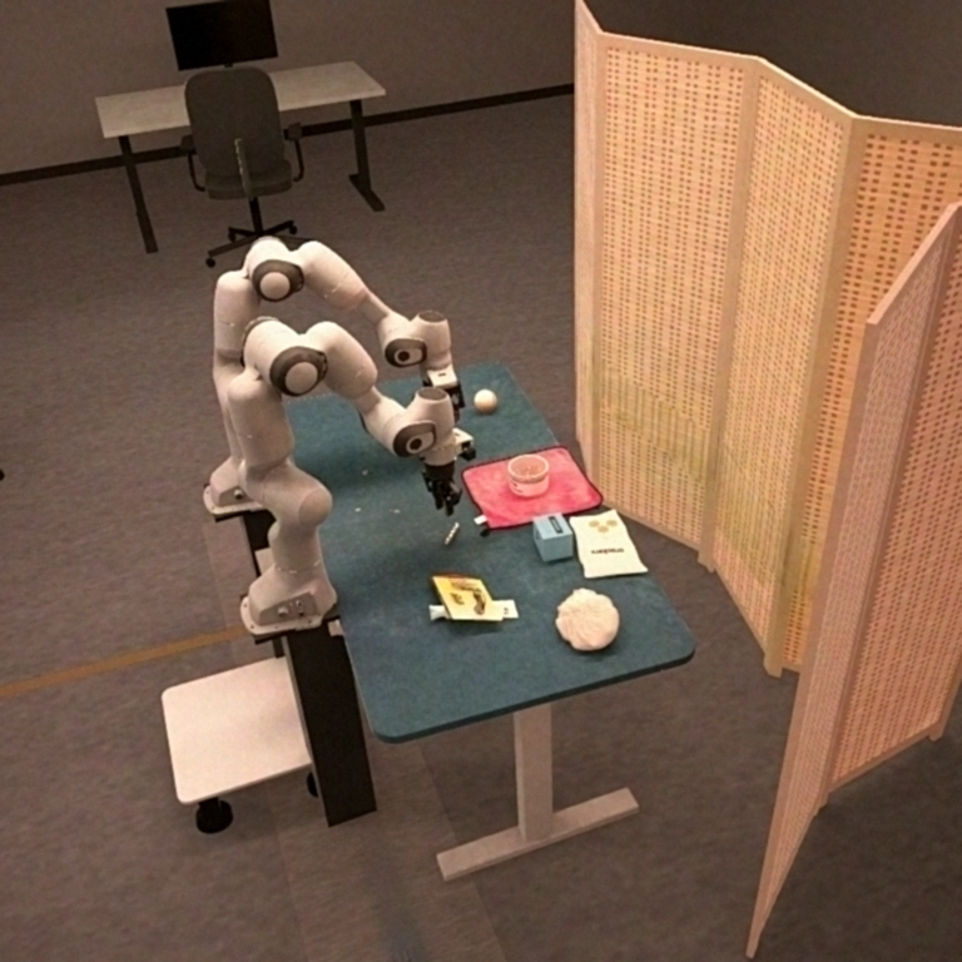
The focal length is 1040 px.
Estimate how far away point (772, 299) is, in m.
2.778
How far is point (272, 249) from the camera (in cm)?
246.4
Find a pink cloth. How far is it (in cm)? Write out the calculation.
Position in the image: (561, 490)
Edge pixels: (473, 502), (584, 474)
Apparent span = √((584 - 473)² + (502 - 474)²) = 114 px
Physical span ≈ 31.7 cm
Distance from the camera = focal length · physical span / apparent span = 1040 · 31.7 / 114 = 289.2 cm
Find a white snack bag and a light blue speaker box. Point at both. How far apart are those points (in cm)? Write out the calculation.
White snack bag: at (609, 558), depth ≈ 252.1 cm
Light blue speaker box: at (558, 532), depth ≈ 252.8 cm
Offset in the image plane ≈ 13.8 cm
Depth offset = 252.8 - 252.1 = 0.7 cm
Distance = √(offset in the image plane² + depth offset²) = √(13.8² + 0.7²) = 13.8 cm
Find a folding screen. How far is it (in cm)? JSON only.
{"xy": [710, 416], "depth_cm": 331.2}
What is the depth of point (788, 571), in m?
2.972
